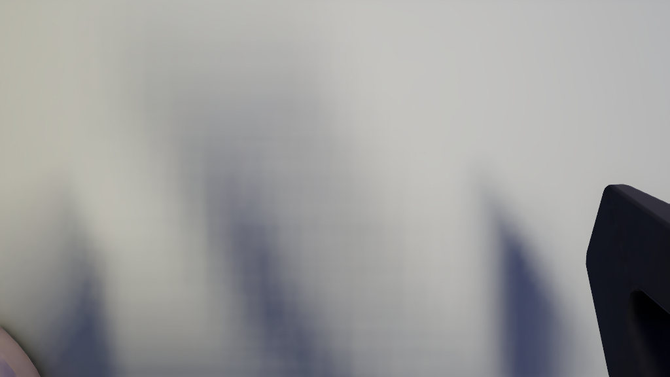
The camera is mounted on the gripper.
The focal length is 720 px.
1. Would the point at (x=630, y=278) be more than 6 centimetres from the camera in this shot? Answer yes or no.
yes
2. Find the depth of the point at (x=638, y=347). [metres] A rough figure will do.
roughly 0.09 metres
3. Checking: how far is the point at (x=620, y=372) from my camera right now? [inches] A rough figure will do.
roughly 4 inches
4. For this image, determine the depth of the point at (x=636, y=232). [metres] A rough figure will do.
roughly 0.09 metres
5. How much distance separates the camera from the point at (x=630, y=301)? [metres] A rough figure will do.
roughly 0.09 metres
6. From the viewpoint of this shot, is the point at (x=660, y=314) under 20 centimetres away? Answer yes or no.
yes
